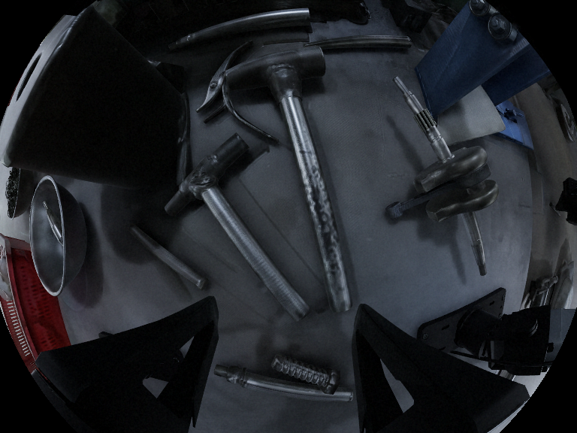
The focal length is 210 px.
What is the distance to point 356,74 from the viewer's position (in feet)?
0.74

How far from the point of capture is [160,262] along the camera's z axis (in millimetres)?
233

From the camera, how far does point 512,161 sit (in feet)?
0.70

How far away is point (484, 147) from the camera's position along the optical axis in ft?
0.71

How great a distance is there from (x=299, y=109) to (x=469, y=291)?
0.34 m

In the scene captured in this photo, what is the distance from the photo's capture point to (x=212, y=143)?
232 millimetres

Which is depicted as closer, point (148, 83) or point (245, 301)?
point (148, 83)

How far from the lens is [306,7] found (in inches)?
8.74

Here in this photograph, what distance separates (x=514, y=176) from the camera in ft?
0.70

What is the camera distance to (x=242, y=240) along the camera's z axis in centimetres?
20.3

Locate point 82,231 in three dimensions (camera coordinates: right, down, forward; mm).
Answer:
(-321, 24, 210)

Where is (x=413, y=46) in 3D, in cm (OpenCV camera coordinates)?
(21.1, -28.6, 22.3)

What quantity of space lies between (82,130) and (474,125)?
402mm

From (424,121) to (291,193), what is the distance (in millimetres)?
166

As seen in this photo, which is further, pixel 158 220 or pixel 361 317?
pixel 158 220

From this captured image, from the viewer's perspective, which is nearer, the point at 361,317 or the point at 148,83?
the point at 361,317

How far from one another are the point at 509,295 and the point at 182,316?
1.611 ft

